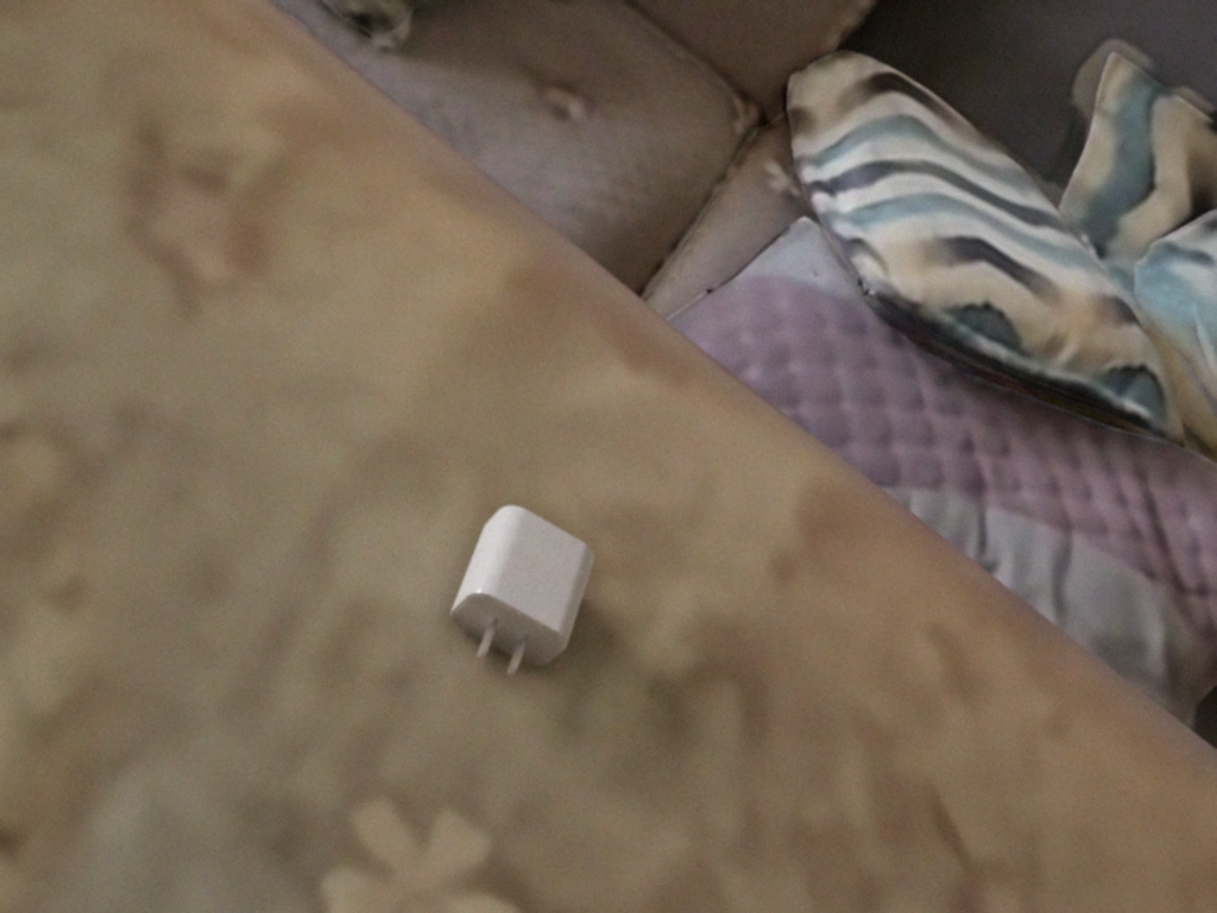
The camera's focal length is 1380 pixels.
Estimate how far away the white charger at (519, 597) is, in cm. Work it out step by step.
Real size ≈ 5.0 cm
Endpoints: (500, 648), (549, 523)
Size in pixels = √((549 - 500)² + (648 - 523)²) = 134 px
Depth = focal length · real size / size in pixels = 1380 · 5.0 / 134 = 51.5 cm
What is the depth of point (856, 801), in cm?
56.0
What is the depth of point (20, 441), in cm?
46.4
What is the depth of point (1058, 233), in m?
1.29
